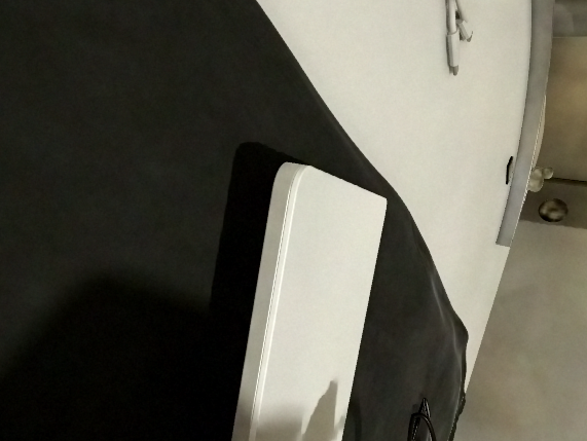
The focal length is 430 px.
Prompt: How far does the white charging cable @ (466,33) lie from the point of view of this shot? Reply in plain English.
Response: The camera is separated from the white charging cable @ (466,33) by 11.5 inches.

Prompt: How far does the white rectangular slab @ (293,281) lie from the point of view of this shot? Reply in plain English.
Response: The camera is separated from the white rectangular slab @ (293,281) by 3.4 inches.

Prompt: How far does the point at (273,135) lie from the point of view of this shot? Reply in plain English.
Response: The camera is separated from the point at (273,135) by 5.1 inches.

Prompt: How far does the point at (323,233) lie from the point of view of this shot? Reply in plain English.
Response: The camera is separated from the point at (323,233) by 4.0 inches.

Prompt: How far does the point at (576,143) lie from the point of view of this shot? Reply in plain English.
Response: The camera is separated from the point at (576,143) by 32.1 inches.

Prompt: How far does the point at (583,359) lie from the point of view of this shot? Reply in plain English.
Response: The camera is separated from the point at (583,359) by 30.4 inches.

